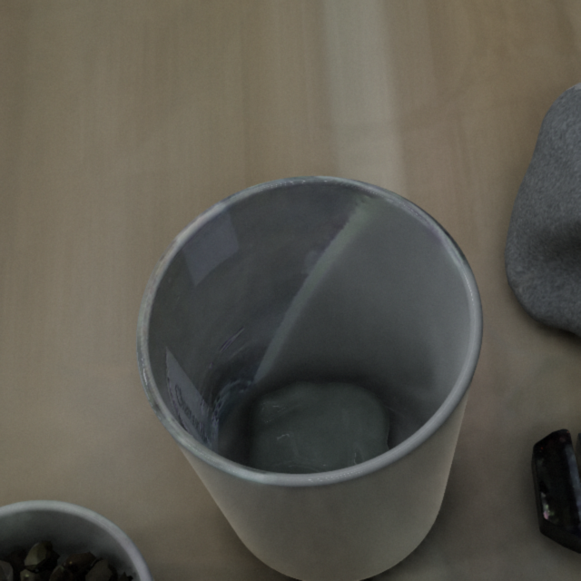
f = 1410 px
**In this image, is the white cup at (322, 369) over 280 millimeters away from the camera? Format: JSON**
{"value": true}

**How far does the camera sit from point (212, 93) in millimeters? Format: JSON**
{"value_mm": 595}

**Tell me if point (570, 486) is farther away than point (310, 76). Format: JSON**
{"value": false}

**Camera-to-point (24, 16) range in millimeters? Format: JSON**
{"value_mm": 627}

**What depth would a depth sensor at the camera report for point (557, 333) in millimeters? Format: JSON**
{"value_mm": 525}

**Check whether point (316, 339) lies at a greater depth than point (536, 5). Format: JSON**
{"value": false}

